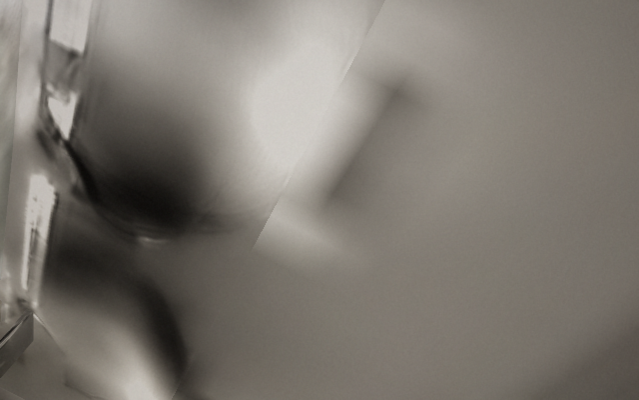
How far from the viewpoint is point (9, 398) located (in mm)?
1128
